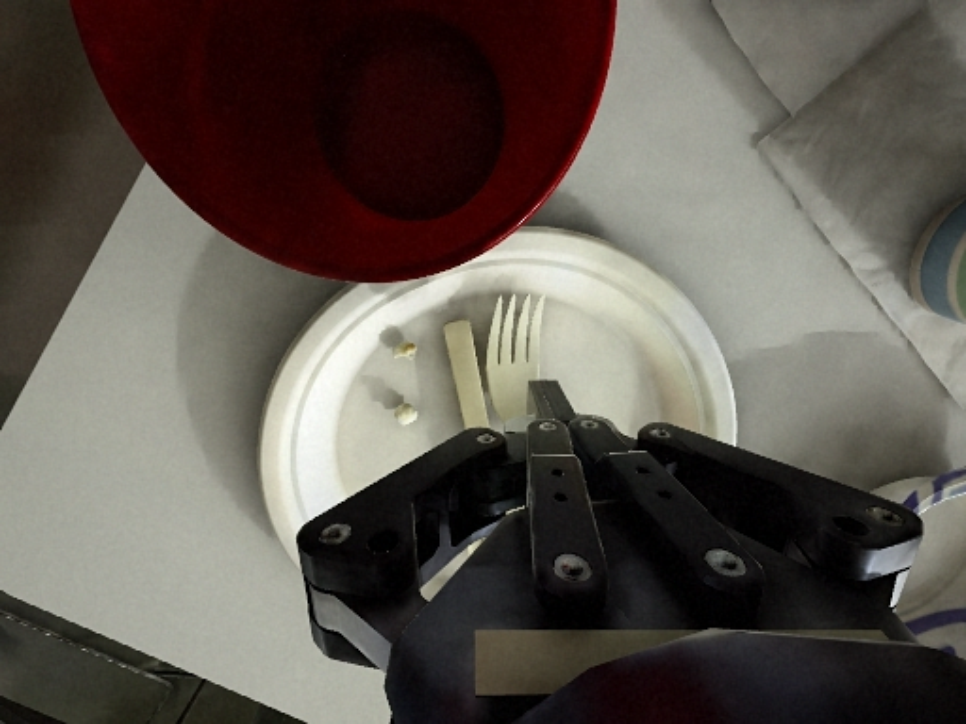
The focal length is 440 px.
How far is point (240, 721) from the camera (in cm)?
130.0
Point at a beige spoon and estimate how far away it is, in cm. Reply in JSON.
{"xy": [472, 404], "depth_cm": 20.0}
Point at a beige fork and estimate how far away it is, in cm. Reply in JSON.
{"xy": [516, 387], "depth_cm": 20.4}
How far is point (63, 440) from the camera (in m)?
0.207
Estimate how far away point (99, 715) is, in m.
1.259
